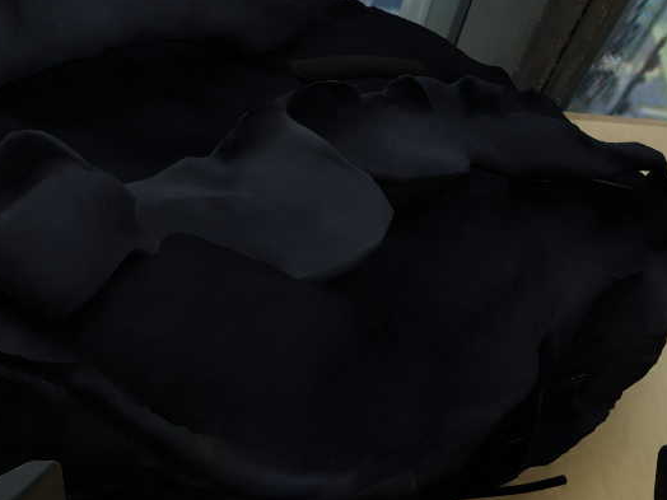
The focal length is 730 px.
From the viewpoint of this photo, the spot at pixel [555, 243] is 383 mm away.
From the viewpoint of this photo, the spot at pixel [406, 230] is 303 mm away.
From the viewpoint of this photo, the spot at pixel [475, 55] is 721 mm away.
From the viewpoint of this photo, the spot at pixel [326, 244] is 223 mm away.
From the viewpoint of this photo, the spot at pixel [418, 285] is 282 mm away.
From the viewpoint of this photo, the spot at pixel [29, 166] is 187 mm away.
